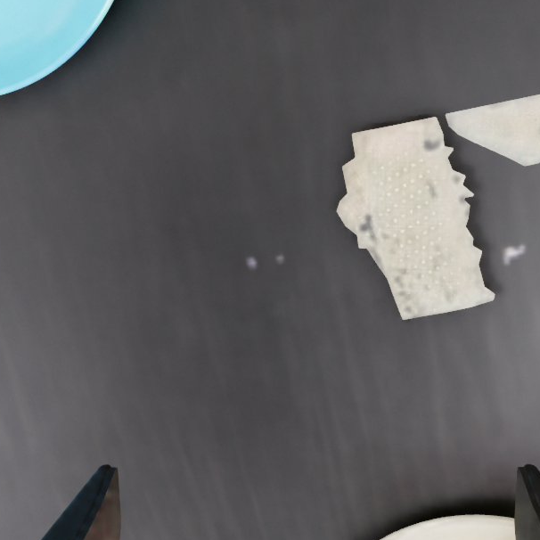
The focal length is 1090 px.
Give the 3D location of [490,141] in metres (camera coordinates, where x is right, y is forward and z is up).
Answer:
(0.053, 0.260, 0.031)

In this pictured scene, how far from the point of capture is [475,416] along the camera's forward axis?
0.280 metres

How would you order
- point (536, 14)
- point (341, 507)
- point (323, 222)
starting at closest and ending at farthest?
point (536, 14) → point (323, 222) → point (341, 507)

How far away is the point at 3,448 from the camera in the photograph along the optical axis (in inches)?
12.35

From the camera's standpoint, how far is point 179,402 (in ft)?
0.976

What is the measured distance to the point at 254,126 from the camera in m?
0.272

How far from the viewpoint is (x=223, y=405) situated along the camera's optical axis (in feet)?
0.967

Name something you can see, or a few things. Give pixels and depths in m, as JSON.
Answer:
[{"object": "cream jagged flat scrap", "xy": [409, 198], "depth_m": 0.266}]

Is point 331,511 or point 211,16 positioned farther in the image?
point 331,511

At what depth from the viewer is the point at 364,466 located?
0.952 feet

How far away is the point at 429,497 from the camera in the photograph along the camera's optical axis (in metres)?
0.289

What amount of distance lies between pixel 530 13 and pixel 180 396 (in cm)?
13.4

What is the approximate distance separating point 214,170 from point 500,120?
0.238ft

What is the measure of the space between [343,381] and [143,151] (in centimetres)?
7.9

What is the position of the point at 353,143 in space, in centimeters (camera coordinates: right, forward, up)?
(2.0, 26.5, 3.1)

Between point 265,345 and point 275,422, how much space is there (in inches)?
0.87

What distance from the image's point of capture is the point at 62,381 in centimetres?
30.4
